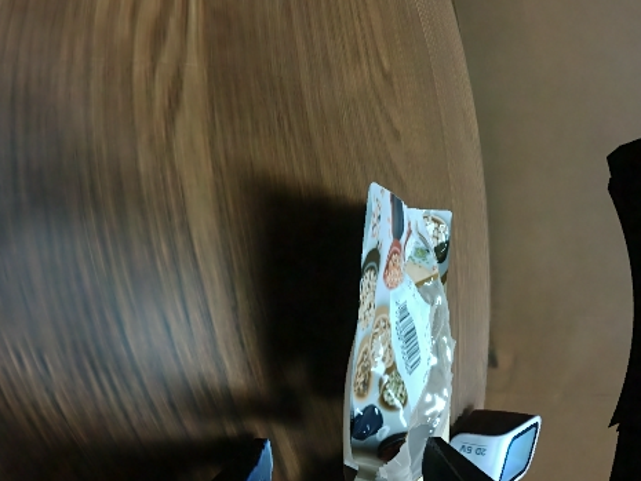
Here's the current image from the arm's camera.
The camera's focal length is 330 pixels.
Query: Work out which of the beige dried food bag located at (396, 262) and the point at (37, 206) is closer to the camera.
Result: the point at (37, 206)
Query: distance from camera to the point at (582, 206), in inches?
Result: 11.6 inches
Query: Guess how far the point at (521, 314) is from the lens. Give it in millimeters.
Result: 373 millimeters
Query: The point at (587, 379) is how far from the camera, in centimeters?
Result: 31.8 centimeters
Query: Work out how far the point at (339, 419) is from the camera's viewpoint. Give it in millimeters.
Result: 127 millimeters
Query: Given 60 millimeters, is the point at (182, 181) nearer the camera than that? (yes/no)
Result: no
